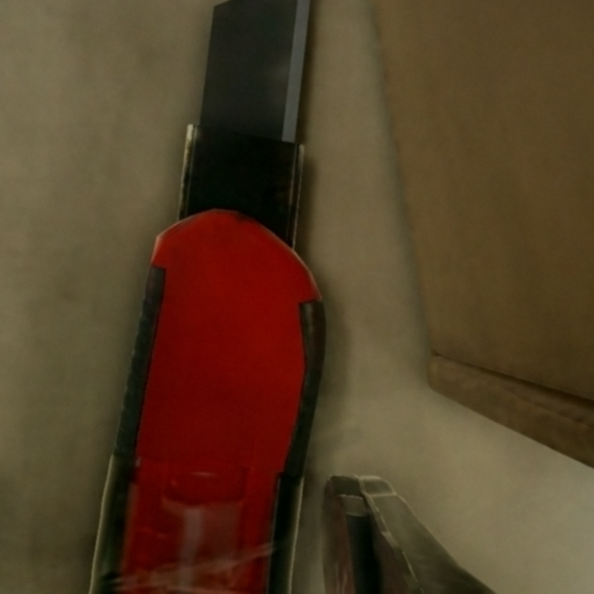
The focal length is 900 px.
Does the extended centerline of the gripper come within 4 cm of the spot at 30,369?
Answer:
Yes.
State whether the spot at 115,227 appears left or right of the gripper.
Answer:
The answer is left.
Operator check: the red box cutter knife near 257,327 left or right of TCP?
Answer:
right
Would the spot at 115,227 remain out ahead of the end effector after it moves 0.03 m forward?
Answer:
Yes.
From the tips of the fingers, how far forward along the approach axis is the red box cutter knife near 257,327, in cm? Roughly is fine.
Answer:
2 cm more.
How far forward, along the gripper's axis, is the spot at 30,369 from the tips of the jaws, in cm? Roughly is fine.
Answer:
Around 2 cm forward.
